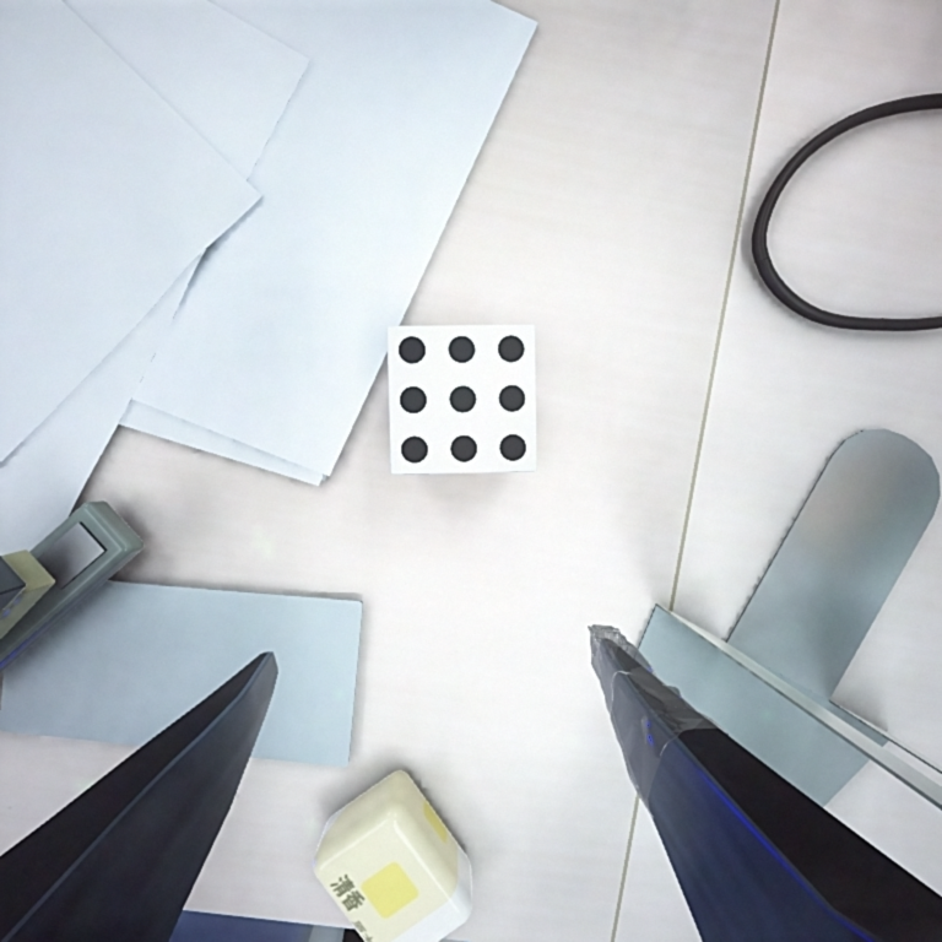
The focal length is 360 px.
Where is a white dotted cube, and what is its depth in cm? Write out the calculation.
Location: (487, 396)
Edges: (460, 325), (463, 473)
Span in pixels = √((463 − 460)² + (473 − 325)²) = 148 px
True span ≈ 5.6 cm
Depth = focal length × true span ÷ span in pixels = 360 × 5.6 ÷ 148 = 13.6 cm
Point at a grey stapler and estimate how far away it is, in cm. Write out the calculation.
Location: (95, 557)
Edges: (22, 550), (73, 609)
Span in pixels = √((73 − 22)² + (609 − 550)²) = 78 px
True span ≈ 3.8 cm
Depth = focal length × true span ÷ span in pixels = 360 × 3.8 ÷ 78 = 17.5 cm
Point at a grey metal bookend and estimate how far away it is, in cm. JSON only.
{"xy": [864, 474], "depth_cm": 20.2}
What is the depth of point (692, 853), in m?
0.065
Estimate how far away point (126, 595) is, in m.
0.185
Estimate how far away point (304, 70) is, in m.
0.183
